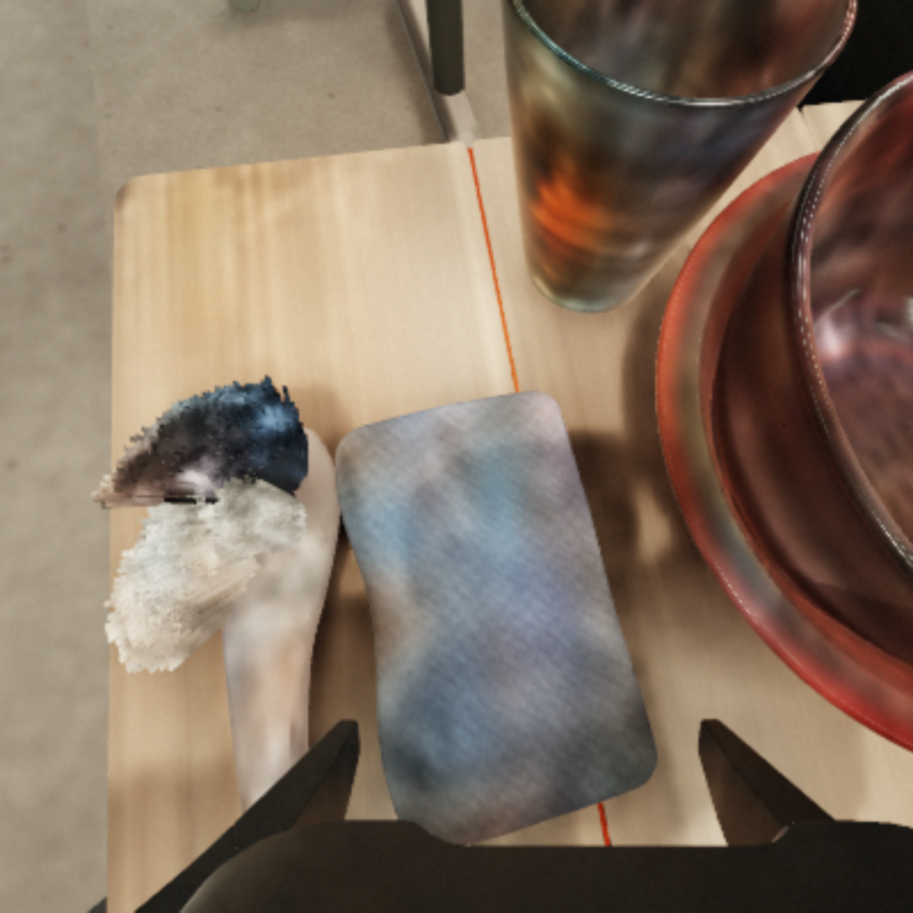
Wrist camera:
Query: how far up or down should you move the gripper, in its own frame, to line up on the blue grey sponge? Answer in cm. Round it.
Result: Move 3 cm up.
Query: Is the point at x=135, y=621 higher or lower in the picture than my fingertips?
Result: The point at x=135, y=621 is higher in the picture.
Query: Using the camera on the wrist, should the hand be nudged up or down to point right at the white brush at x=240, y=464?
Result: Up, as the camera sees it.
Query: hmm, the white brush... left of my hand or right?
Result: I'd say left.
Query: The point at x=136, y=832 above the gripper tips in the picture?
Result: No.
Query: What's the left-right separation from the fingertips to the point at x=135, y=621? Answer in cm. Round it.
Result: 10 cm to the left to line up with the point at x=135, y=621.
